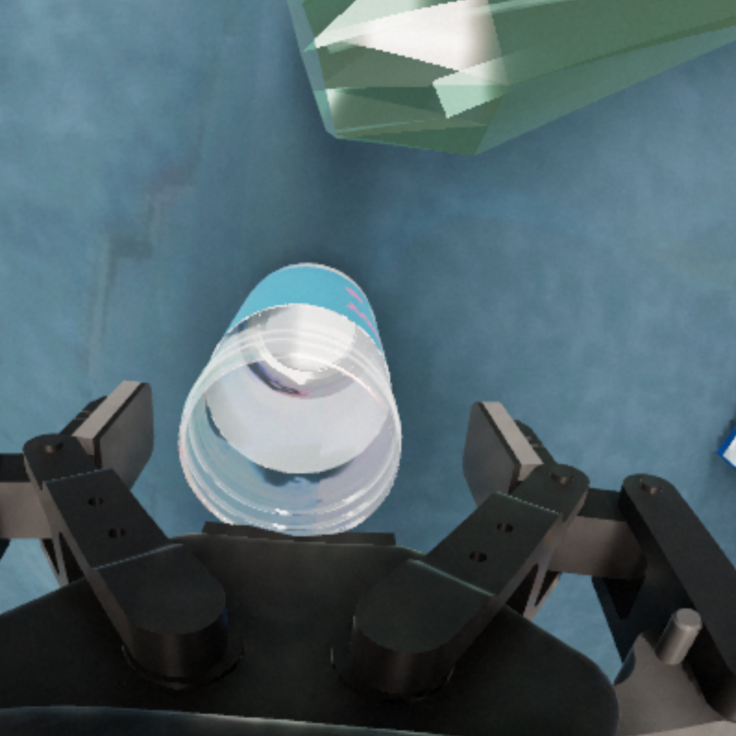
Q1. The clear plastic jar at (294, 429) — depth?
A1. 20.1 cm.

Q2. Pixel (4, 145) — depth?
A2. 19.3 cm.

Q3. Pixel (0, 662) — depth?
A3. 5.0 cm.

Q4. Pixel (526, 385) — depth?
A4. 24.6 cm.

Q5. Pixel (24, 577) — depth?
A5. 27.8 cm.

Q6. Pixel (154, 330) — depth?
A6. 22.7 cm.

